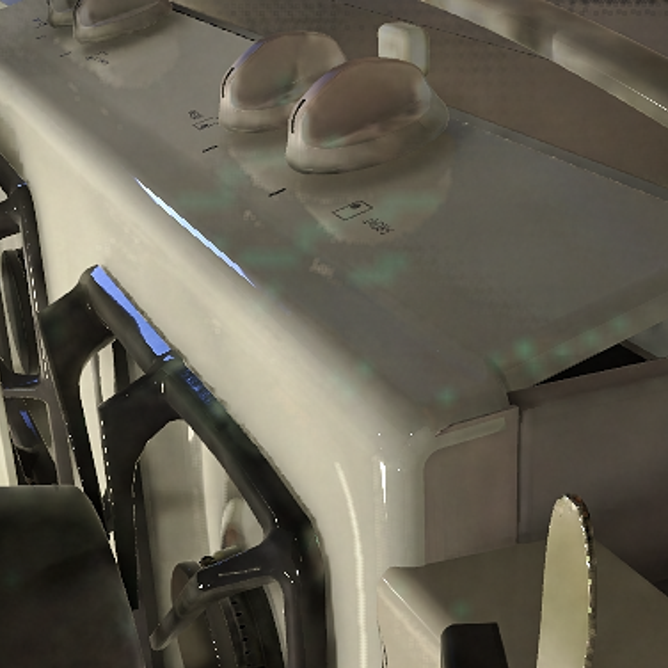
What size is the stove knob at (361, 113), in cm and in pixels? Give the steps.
Actual size ≈ 5.1 cm
Edges: (288, 143), (429, 87)
Size in the image = √((429 - 288)² + (143 - 87)²) = 152 px
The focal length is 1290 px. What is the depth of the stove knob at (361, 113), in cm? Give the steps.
Depth = focal length · actual size / size in the image = 1290 · 5.1 / 152 = 43.3 cm
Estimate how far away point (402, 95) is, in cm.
42.2
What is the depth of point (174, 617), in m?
0.381
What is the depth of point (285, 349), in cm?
32.3
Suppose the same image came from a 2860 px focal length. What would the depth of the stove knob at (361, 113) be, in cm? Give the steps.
Depth = focal length · actual size / size in the image = 2860 · 5.1 / 152 = 96.0 cm
